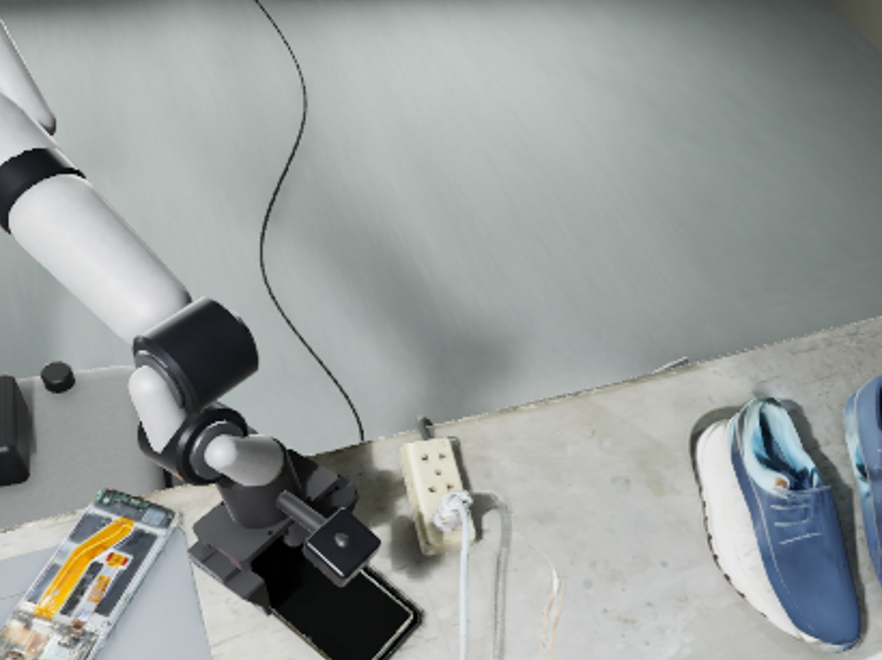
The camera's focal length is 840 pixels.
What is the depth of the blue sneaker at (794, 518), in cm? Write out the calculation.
Real size ~ 26.8 cm
Endpoints: (757, 398), (837, 653)
Size in the image = sqrt((837 - 757)**2 + (653 - 398)**2) = 267 px
Distance = focal length * real size / size in the image = 840 * 26.8 / 267 = 84.3 cm
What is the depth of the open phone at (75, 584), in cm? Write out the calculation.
Real size ~ 7.9 cm
Endpoints: (45, 566), (122, 614)
Size in the image = sqrt((122 - 45)**2 + (614 - 566)**2) = 91 px
Distance = focal length * real size / size in the image = 840 * 7.9 / 91 = 72.9 cm
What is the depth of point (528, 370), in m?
1.688
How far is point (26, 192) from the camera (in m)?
0.553
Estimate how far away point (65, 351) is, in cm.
148.3
